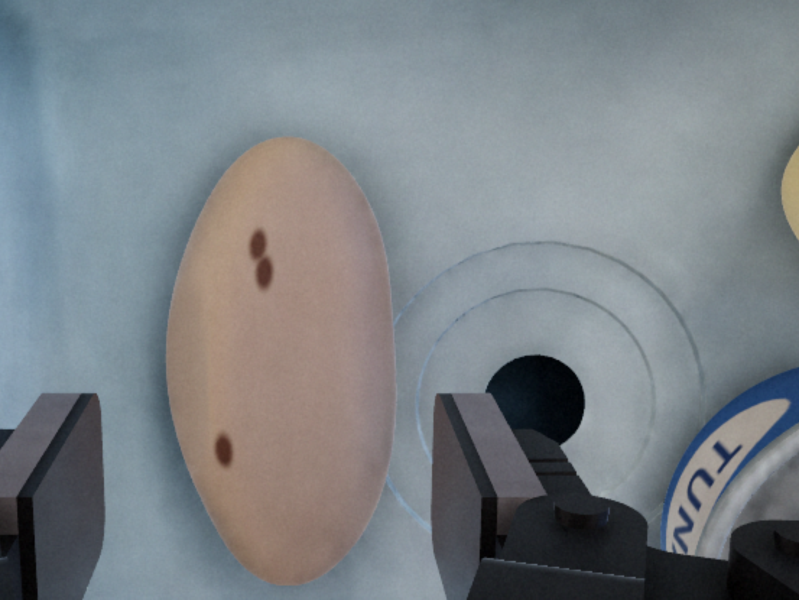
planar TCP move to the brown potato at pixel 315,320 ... Right 0.3 inches, then up 0.5 inches.
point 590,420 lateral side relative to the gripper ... Right.
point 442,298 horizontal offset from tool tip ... Right 1.1 inches.
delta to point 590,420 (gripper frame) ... Right 2.2 inches, then down 0.5 inches, then forward 2.4 inches.
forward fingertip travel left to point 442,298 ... 2.4 inches.
